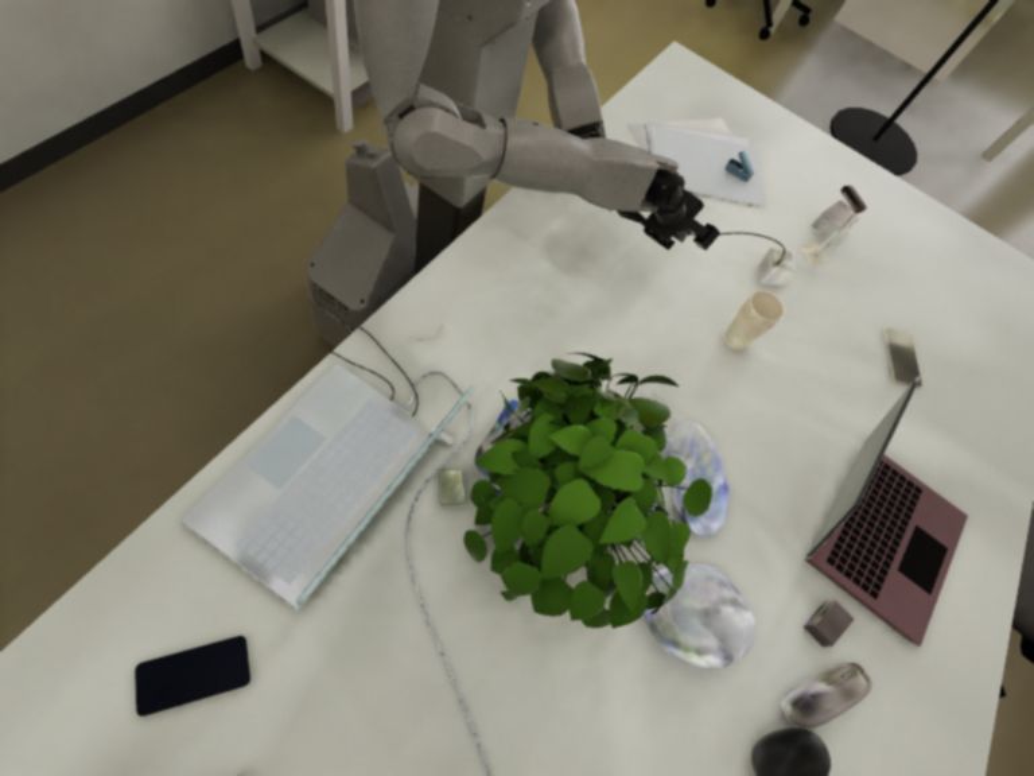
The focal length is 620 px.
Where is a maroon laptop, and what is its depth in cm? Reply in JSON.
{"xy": [859, 543], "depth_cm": 118.2}
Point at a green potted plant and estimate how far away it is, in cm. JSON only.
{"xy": [562, 487], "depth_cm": 85.4}
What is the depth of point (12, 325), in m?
1.847
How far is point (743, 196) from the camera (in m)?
1.585
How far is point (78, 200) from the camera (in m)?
2.083
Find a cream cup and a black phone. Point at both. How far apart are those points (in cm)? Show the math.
Cream cup: at (742, 330), depth ≈ 130.2 cm
Black phone: at (177, 668), depth ≈ 89.7 cm
Gap in the image plane ≈ 110.5 cm
Depth gap = 130.2 − 89.7 = 40.5 cm
Distance = √(gap in the image plane² + depth gap²) = √(110.5² + 40.5²) = 117.7 cm
